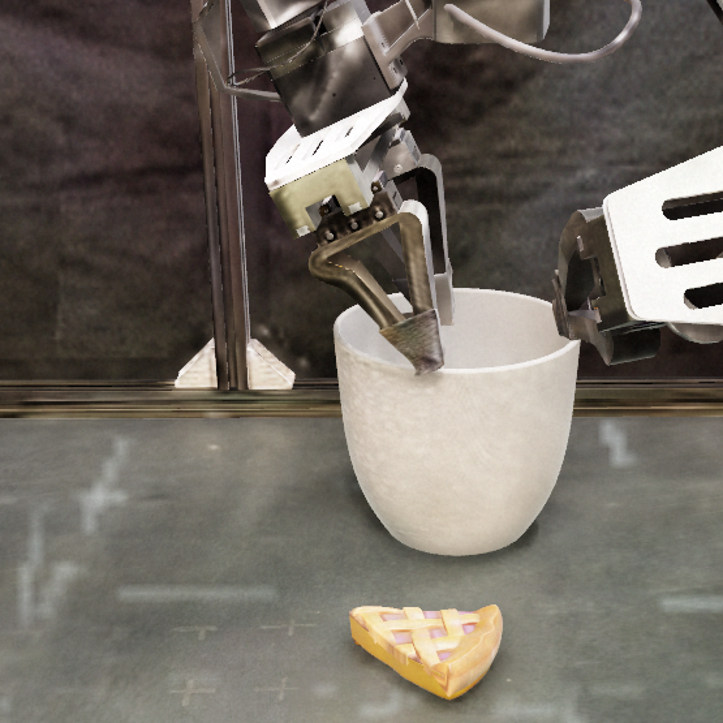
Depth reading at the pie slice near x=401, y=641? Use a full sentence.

The z-distance from the camera to the pie slice near x=401, y=641 is 26.3 inches.

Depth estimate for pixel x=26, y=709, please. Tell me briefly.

Along the camera's viewing axis, pixel x=26, y=709 is 25.7 inches out.

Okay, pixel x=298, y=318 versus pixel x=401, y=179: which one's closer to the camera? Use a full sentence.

The nearer to the camera, of pixel x=298, y=318 and pixel x=401, y=179, is pixel x=401, y=179.

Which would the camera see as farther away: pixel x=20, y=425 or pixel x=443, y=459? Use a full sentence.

Of pixel x=20, y=425 and pixel x=443, y=459, the more remote from the camera is pixel x=20, y=425.

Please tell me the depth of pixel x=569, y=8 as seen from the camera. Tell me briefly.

Judging by eye, pixel x=569, y=8 is 35.0 inches from the camera.

